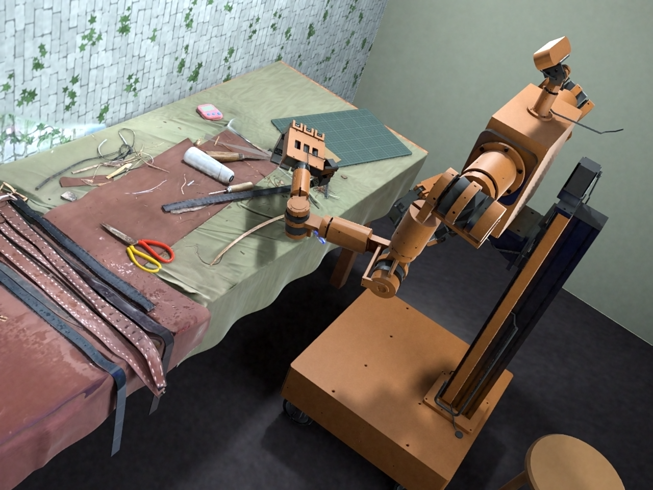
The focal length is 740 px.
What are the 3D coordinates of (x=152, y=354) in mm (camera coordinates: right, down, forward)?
(-403, 255, 1706)

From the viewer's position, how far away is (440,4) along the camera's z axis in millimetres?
3395

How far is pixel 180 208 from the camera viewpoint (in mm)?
2113

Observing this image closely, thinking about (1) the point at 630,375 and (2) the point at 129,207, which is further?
(1) the point at 630,375

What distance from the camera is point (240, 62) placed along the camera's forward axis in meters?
2.76

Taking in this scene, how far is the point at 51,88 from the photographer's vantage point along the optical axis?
6.694ft

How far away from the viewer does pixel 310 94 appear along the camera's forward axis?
9.278 feet

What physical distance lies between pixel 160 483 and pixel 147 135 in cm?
109.9

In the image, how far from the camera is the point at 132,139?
2.30m

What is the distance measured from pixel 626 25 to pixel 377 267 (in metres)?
1.82

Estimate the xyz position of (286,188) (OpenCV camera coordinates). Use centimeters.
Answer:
(-12.7, -17.8, 232.4)

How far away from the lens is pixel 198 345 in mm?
1957

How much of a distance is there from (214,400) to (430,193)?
1325 mm

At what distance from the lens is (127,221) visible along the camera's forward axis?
6.631 ft

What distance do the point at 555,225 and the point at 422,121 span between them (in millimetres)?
1882

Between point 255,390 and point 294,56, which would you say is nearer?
point 255,390

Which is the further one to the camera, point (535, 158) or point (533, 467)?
point (533, 467)
